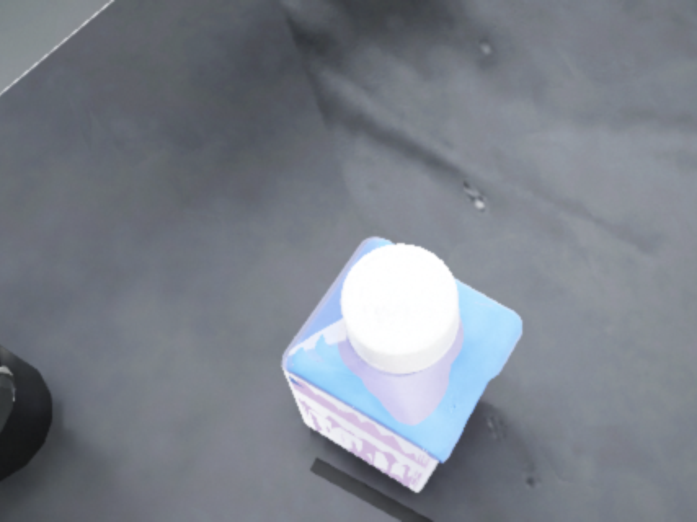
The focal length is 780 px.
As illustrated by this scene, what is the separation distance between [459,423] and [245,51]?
33.0 centimetres

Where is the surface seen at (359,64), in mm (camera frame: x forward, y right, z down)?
(518, 8, -131)

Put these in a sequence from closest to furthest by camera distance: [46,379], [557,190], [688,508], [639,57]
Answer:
1. [688,508]
2. [46,379]
3. [557,190]
4. [639,57]

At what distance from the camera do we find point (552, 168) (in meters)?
0.488

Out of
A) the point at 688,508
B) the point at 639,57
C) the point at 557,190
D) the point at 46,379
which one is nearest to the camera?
the point at 688,508

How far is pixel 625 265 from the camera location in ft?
1.516

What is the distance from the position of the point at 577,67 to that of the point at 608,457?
253 millimetres

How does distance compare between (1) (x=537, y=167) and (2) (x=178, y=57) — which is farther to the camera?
(2) (x=178, y=57)

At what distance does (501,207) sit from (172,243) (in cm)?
20.3

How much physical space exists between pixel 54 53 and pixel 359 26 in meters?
0.209

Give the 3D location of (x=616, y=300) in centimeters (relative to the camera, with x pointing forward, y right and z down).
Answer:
(45.4, 15.6, 2.3)

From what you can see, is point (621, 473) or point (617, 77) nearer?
point (621, 473)

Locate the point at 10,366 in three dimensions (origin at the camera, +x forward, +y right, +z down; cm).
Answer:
(39.4, -17.2, 5.4)

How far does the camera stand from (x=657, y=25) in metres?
0.528

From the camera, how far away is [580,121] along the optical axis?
1.640 ft

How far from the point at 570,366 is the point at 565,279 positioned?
0.052 metres

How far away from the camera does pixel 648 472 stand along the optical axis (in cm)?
41.8

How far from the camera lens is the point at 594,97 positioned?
0.507 metres

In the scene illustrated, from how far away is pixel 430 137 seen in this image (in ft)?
1.626

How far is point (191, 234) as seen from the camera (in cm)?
47.5

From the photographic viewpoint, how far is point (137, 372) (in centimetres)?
44.3

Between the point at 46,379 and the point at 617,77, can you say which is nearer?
the point at 46,379

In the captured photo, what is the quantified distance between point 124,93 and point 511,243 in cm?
27.0
